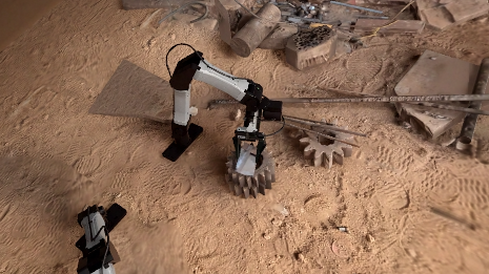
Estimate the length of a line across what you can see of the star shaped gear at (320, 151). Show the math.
Physical span: about 16.2 cm
Edge pixels: (299, 145), (342, 158)
Span in pixels = sqrt((342 - 299)^2 + (158 - 145)^2) = 45 px
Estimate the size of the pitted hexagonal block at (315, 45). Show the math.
Physical span: about 22.3 cm
Edge pixels: (286, 55), (336, 39)
Span in pixels = sqrt((336 - 286)^2 + (55 - 39)^2) = 52 px
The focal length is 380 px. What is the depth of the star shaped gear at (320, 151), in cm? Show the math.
Depth = focal length * physical span / span in pixels = 380 * 16.2 / 45 = 136.8 cm
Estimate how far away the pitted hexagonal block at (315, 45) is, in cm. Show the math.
Depth = focal length * physical span / span in pixels = 380 * 22.3 / 52 = 163.0 cm
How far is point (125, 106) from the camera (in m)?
1.744
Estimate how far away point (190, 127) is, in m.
1.611
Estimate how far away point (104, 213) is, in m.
1.264
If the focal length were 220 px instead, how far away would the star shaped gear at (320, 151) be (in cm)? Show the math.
Depth = focal length * physical span / span in pixels = 220 * 16.2 / 45 = 79.2 cm
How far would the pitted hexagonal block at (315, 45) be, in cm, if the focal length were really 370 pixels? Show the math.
Depth = focal length * physical span / span in pixels = 370 * 22.3 / 52 = 158.7 cm
